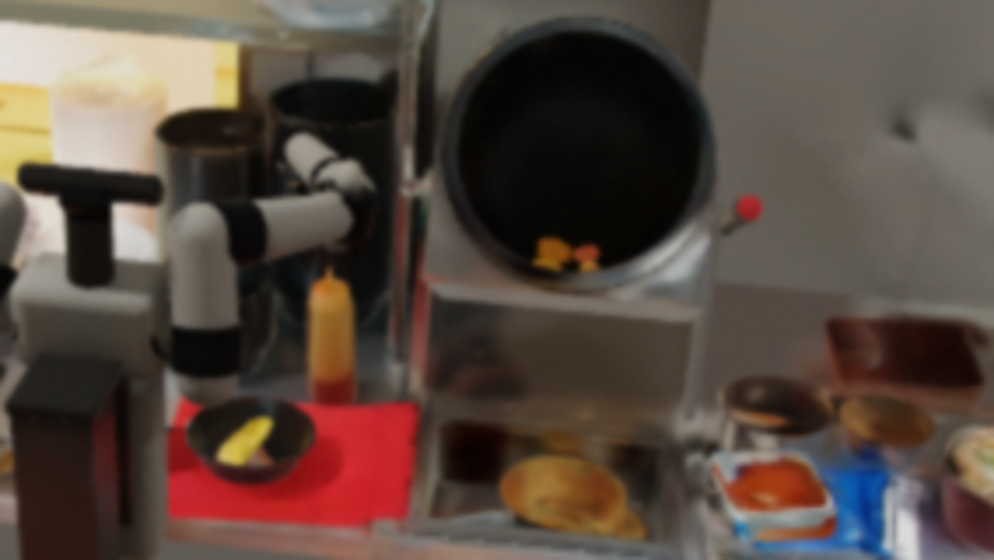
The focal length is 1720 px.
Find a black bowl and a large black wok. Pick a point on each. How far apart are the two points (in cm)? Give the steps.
Black bowl: at (302, 432), depth ~ 270.7 cm
Large black wok: at (635, 183), depth ~ 285.5 cm
Difference in the image plane ~ 67.1 cm
Depth difference = 285.5 - 270.7 = 14.8 cm
Distance = sqrt(difference in the image plane**2 + depth difference**2) = sqrt(67.1**2 + 14.8**2) = 68.7 cm
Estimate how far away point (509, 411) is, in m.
2.88
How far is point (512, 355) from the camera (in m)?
3.04
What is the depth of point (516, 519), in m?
2.71
